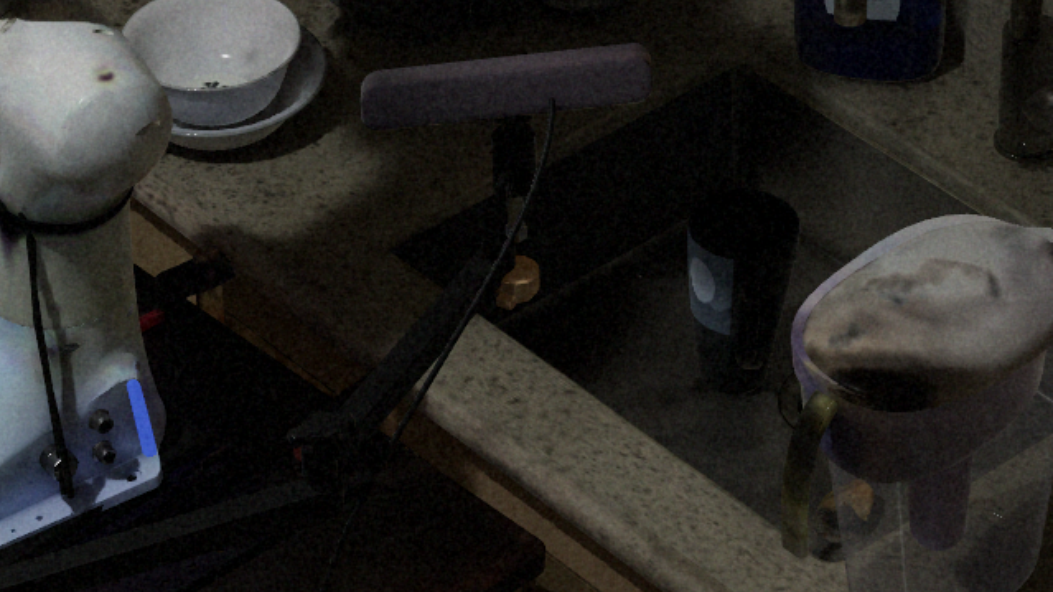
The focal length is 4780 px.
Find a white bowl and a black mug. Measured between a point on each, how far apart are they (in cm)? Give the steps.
White bowl: pixel (252, 37), depth ≈ 393.5 cm
Black mug: pixel (742, 271), depth ≈ 374.0 cm
Offset across the image ≈ 43.4 cm
Depth offset = 393.5 - 374.0 = 19.5 cm
Straight-line distance = √(offset across the image² + depth offset²) = √(43.4² + 19.5²) = 47.6 cm
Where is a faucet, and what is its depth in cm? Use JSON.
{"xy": [852, 14], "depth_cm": 359.6}
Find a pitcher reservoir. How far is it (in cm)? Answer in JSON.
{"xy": [856, 444], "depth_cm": 323.8}
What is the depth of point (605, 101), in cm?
295.4
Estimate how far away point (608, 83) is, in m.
2.95
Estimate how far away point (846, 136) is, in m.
3.90
